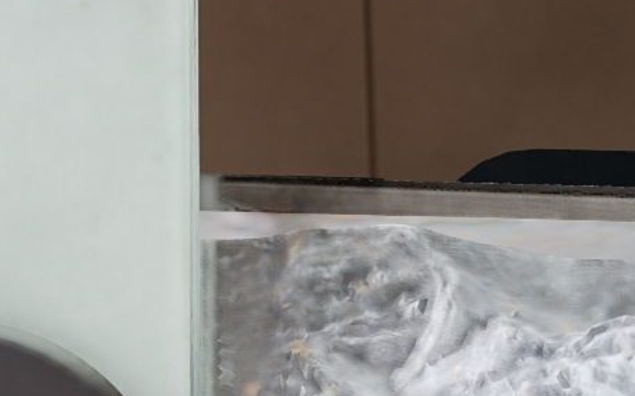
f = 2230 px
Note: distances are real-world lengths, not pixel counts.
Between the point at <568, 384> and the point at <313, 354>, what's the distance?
9.7 cm
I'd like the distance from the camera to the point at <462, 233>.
91.4 cm
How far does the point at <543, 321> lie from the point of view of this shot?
85.2 cm
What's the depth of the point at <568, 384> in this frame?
79.9 cm
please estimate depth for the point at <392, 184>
89.5 cm
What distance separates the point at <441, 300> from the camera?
82.7 cm
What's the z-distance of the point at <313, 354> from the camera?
83.2 cm
